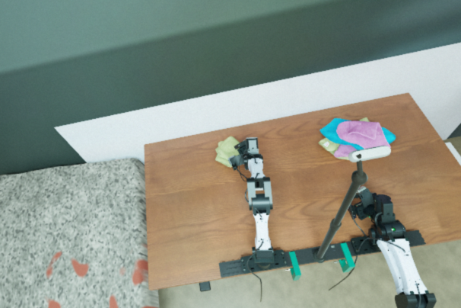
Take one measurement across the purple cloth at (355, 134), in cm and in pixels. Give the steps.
Physical size ≈ 23.0 cm
Edges: (337, 134), (383, 134)
Size in the image = 383 − 337 = 46 px
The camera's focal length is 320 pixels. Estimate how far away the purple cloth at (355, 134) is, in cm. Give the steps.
Depth = focal length × physical size ÷ size in the image = 320 × 23.0 ÷ 46 = 160.0 cm
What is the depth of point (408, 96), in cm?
184.2
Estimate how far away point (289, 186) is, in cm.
165.5
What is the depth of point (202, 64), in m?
1.495
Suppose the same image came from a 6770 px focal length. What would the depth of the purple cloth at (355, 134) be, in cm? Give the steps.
Depth = focal length × physical size ÷ size in the image = 6770 × 23.0 ÷ 46 = 3385.0 cm
